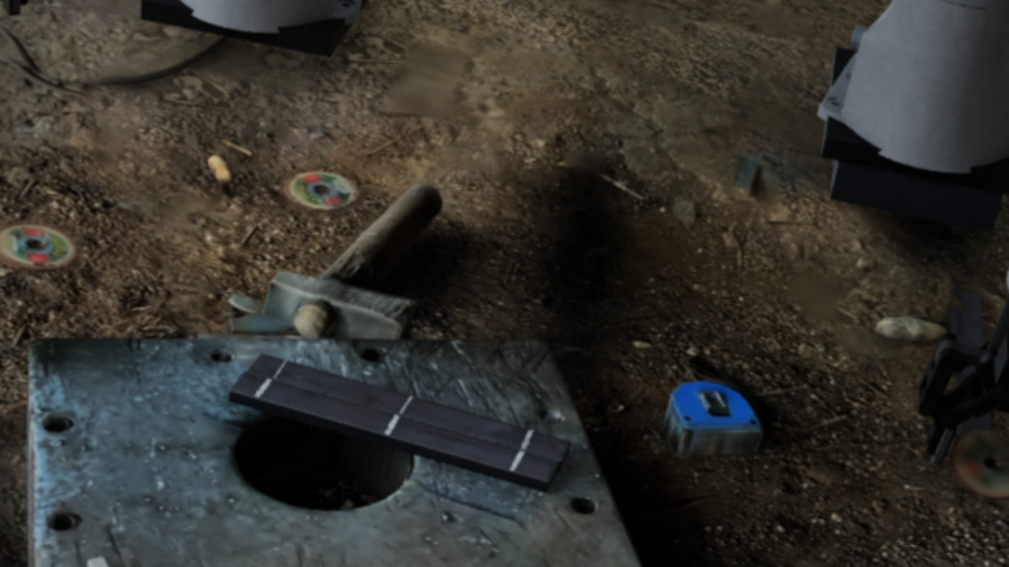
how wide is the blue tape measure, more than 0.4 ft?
no
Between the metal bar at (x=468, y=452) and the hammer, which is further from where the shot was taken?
The hammer is more distant.
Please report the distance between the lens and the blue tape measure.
About 5 ft.
